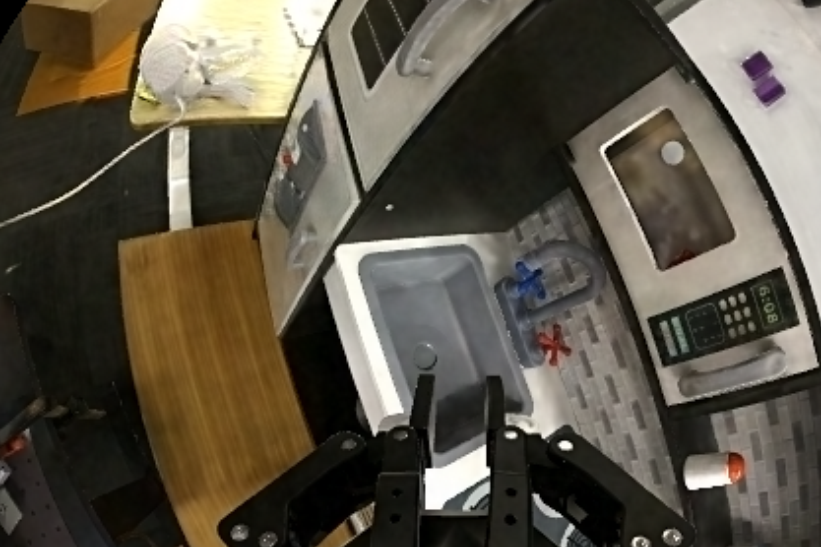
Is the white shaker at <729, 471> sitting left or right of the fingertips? right
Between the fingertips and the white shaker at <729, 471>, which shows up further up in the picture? the fingertips
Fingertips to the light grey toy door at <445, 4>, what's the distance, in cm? about 22.8 cm
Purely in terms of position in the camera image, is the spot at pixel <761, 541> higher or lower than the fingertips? lower
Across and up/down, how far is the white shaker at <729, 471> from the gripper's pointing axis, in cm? right by 24.3 cm, down by 13.5 cm
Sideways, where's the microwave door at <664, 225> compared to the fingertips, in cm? right by 17.8 cm
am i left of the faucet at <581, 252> yes
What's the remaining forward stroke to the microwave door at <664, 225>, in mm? about 158 mm
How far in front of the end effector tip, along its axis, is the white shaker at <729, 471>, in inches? about 1.7 in
